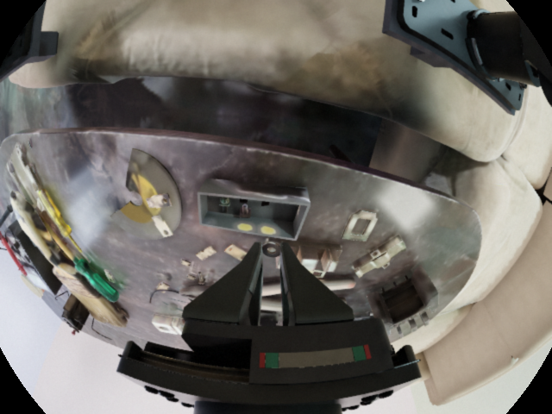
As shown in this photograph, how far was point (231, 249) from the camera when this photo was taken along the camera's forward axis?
0.21 meters

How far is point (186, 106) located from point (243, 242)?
0.58 meters

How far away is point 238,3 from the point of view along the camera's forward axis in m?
0.19

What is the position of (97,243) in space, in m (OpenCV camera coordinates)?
(-0.232, 0.048, 0.207)

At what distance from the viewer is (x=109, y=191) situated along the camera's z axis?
0.557ft

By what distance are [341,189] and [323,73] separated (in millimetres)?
179

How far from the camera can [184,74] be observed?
11.08 inches

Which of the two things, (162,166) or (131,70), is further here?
(131,70)

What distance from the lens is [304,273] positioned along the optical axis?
3.66 inches

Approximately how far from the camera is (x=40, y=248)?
6.88 inches

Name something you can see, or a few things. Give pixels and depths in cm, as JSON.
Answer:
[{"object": "contactor housing", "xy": [410, 295], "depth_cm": 23.4}, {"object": "black electrical component", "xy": [74, 310], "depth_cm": 24.6}, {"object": "yellow screwdriver", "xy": [52, 207], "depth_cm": 16.4}, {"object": "metal contact bracket", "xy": [391, 245], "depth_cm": 20.6}, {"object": "paint brush", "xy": [85, 290], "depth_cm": 22.9}, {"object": "grey cover", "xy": [277, 216], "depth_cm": 18.6}]

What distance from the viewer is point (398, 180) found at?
0.575 ft

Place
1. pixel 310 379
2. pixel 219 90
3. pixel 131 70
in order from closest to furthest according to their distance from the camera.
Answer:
pixel 310 379 < pixel 131 70 < pixel 219 90

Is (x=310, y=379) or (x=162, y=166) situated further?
(x=162, y=166)

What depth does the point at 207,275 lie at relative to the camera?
0.765ft

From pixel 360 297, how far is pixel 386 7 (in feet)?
1.10

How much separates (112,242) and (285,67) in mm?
322

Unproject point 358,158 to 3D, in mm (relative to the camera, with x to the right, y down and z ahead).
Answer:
(290, -172, 700)
